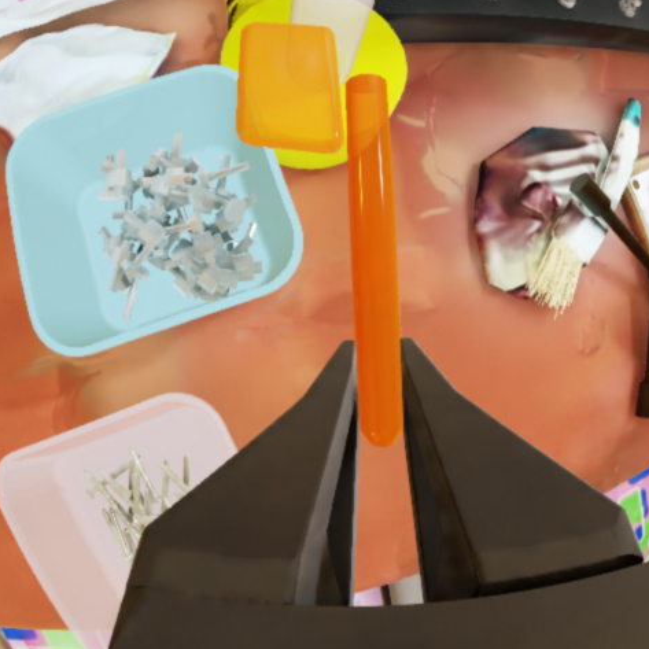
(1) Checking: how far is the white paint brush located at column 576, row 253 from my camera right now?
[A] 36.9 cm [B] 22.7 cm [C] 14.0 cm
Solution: [B]
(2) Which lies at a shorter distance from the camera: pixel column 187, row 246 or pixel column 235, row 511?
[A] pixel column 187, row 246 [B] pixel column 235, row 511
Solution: [B]
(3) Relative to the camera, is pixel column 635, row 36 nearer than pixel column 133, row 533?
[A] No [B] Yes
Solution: [A]
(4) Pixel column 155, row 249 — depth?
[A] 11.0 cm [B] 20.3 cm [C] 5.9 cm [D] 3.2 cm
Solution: [B]
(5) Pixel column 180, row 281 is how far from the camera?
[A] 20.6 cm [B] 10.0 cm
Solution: [A]
